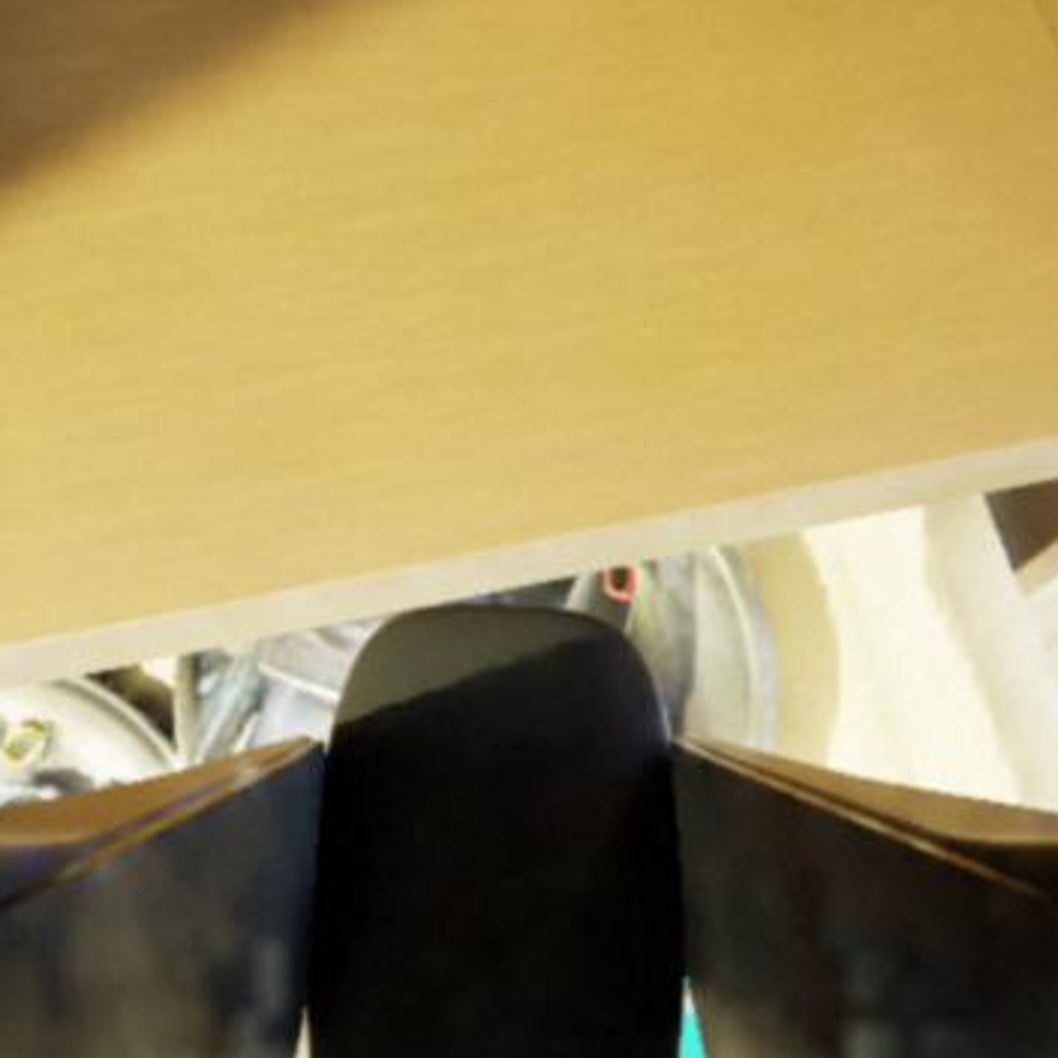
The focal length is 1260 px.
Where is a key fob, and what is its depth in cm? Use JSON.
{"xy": [443, 1017], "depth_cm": 10.0}
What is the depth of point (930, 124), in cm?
20.3
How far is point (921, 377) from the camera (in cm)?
18.6
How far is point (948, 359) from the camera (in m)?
0.19
